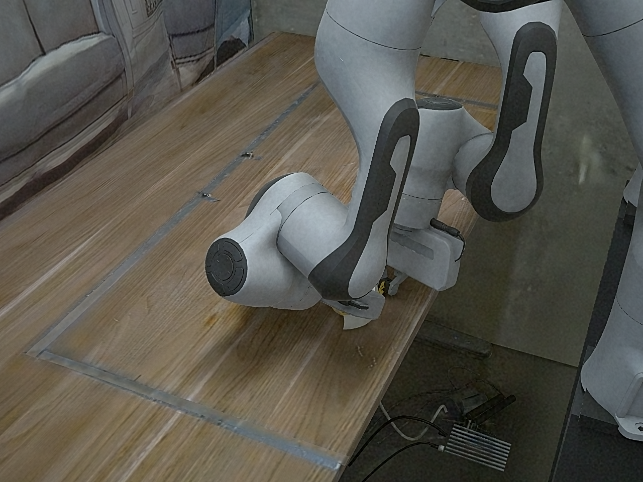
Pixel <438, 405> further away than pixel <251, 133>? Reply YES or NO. YES
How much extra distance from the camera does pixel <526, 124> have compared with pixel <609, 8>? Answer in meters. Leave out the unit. 0.281
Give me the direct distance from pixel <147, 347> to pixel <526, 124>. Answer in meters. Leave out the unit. 0.594
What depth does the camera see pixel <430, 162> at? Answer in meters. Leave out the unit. 1.079
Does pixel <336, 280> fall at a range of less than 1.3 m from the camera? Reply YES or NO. YES
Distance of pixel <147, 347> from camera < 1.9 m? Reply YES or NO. YES
